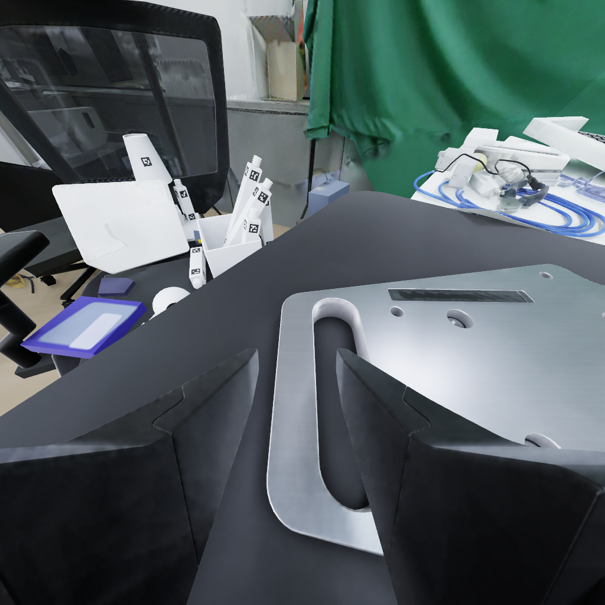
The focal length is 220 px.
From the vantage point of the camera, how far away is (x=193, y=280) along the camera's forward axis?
20.12 inches

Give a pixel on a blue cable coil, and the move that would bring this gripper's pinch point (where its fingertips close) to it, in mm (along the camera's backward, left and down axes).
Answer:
(579, 210), offset (-261, -455, -176)

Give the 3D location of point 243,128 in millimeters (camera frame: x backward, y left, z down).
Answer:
(-1404, 387, -1134)

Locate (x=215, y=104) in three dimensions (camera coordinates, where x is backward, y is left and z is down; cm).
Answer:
(-68.0, 27.3, -62.4)

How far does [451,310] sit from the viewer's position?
5.52 inches

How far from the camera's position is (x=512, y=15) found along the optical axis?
2.125 feet

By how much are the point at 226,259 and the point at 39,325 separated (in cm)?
125.6

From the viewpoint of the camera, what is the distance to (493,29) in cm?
68.1

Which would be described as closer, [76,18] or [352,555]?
[352,555]

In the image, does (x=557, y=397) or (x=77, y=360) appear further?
(x=77, y=360)

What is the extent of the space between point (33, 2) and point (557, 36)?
132.1 cm

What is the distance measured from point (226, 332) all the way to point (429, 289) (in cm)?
14.6

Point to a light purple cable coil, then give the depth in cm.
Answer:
[587,188], 40.4 cm

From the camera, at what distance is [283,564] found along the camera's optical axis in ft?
0.26

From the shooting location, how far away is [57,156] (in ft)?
2.03

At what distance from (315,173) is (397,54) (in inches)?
25.19

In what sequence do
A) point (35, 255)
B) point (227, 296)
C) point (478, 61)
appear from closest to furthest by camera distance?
1. point (227, 296)
2. point (35, 255)
3. point (478, 61)

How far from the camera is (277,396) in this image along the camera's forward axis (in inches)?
3.96

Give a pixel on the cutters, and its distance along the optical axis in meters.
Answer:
(511,202), 0.358 meters

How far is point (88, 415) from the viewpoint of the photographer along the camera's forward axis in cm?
11.2
